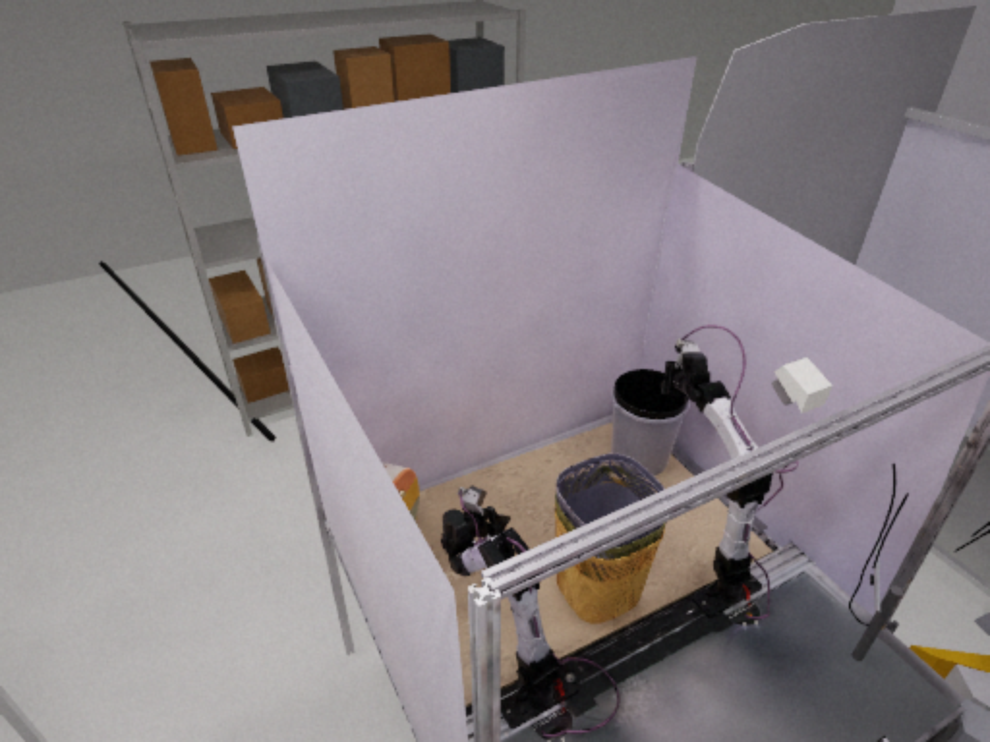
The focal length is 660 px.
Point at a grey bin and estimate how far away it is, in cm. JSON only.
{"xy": [648, 439], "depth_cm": 208.7}
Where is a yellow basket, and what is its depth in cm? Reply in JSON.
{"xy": [588, 592], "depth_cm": 167.7}
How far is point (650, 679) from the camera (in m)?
1.638
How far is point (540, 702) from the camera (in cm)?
155.1
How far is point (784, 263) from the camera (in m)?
1.731
